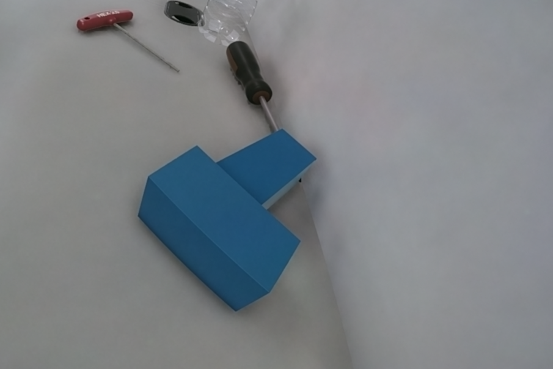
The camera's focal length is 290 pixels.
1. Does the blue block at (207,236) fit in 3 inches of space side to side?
Yes.
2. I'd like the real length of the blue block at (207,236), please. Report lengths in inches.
3.2
